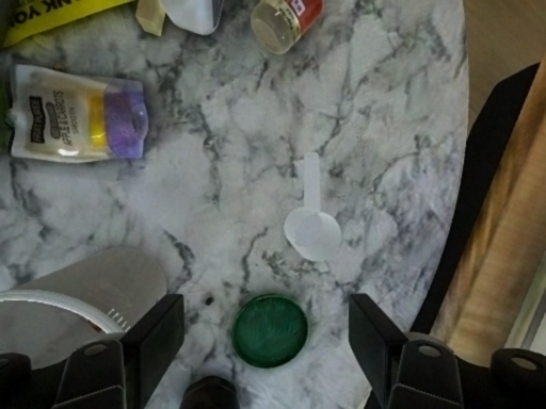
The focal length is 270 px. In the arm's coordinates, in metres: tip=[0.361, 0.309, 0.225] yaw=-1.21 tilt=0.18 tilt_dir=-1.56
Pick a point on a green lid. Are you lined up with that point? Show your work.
Green lid: at (269, 330)
Where the gripper would land: (244, 228)
Offset right in the picture ≈ 0.026 m
Offset up in the picture ≈ -0.117 m
Picture right, in the arm's axes = (cos(yaw), sin(yaw)) = (cos(-1.21), sin(-1.21)) = (0.353, -0.936)
Picture up, in the arm's axes = (-sin(yaw), cos(yaw)) = (0.936, 0.353)
Move = offset right · picture right + offset up · picture up = 0.026 · (0.353, -0.936) + (-0.117) · (0.936, 0.353) = (-0.100, -0.066) m
New position = tip + move = (0.361, 0.309) + (-0.100, -0.066) = (0.261, 0.243) m
Length of the move = √((-0.100)² + (-0.066)²) = 0.120 m
Lined up (within 0.02 m)? 0.120 ≥ 0.02, so no
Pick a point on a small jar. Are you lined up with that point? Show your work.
Small jar: at (278, 17)
Where the gripper would land: (244, 228)
Offset right in the picture ≈ 0.028 m
Offset up in the picture ≈ 0.188 m
Picture right, in the arm's axes = (cos(yaw), sin(yaw)) = (cos(-1.21), sin(-1.21)) = (0.353, -0.936)
Picture up, in the arm's axes = (-sin(yaw), cos(yaw)) = (0.936, 0.353)
Move = offset right · picture right + offset up · picture up = 0.028 · (0.353, -0.936) + 0.188 · (0.936, 0.353) = (0.186, 0.040) m
New position = tip + move = (0.361, 0.309) + (0.186, 0.040) = (0.547, 0.349) m
Length of the move = √(0.186² + 0.040²) = 0.190 m
Lined up (within 0.02 m)? 0.190 ≥ 0.02, so no
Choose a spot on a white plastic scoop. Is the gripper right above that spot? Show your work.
White plastic scoop: at (316, 231)
Where the gripper would land: (244, 228)
Offset right in the picture ≈ 0.079 m
Offset up in the picture ≈ -0.005 m
Picture right, in the arm's axes = (cos(yaw), sin(yaw)) = (cos(-1.21), sin(-1.21)) = (0.353, -0.936)
Picture up, in the arm's axes = (-sin(yaw), cos(yaw)) = (0.936, 0.353)
Move = offset right · picture right + offset up · picture up = 0.079 · (0.353, -0.936) + (-0.005) · (0.936, 0.353) = (0.023, -0.076) m
New position = tip + move = (0.361, 0.309) + (0.023, -0.076) = (0.384, 0.233) m
Length of the move = √(0.023² + (-0.076)²) = 0.079 m
Lined up (within 0.02 m)? 0.079 ≥ 0.02, so no
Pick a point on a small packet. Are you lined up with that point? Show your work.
Small packet: at (63, 103)
Where the gripper would land: (244, 228)
Offset right in the picture ≈ -0.150 m
Offset up in the picture ≈ 0.116 m
Picture right, in the arm's axes = (cos(yaw), sin(yaw)) = (cos(-1.21), sin(-1.21)) = (0.353, -0.936)
Picture up, in the arm's axes = (-sin(yaw), cos(yaw)) = (0.936, 0.353)
Move = offset right · picture right + offset up · picture up = -0.150 · (0.353, -0.936) + 0.116 · (0.936, 0.353) = (0.056, 0.181) m
New position = tip + move = (0.361, 0.309) + (0.056, 0.181) = (0.417, 0.490) m
Length of the move = √(0.056² + 0.181²) = 0.189 m
Lined up (within 0.02 m)? 0.189 ≥ 0.02, so no
